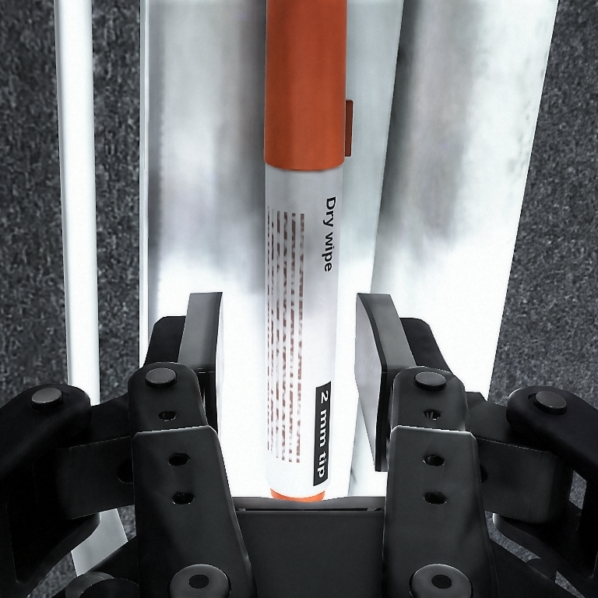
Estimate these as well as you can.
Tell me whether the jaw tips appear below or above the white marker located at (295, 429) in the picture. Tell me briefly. In the picture, the jaw tips are above the white marker located at (295, 429).
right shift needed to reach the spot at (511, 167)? Yes.
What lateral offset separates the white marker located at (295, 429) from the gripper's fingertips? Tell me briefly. My estimate is 0.2 centimetres to the right.
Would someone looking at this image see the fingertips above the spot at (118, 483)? Yes.
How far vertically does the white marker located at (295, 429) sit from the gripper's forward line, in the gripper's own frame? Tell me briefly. Around 3.4 centimetres down, I think.
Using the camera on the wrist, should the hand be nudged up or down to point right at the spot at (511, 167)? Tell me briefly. Direction: up.
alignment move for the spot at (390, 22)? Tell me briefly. Roughly 2.4 centimetres to the right and 6.2 centimetres up.
